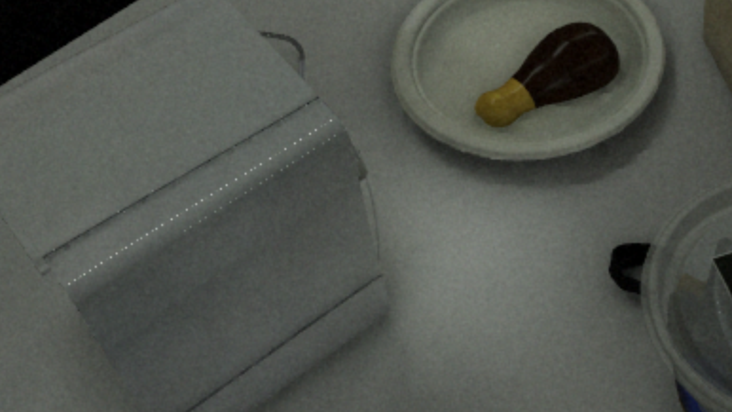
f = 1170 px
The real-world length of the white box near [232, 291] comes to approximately 17.0 centimetres.
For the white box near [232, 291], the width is 11.5 centimetres.
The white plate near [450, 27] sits 67.8 centimetres from the camera.
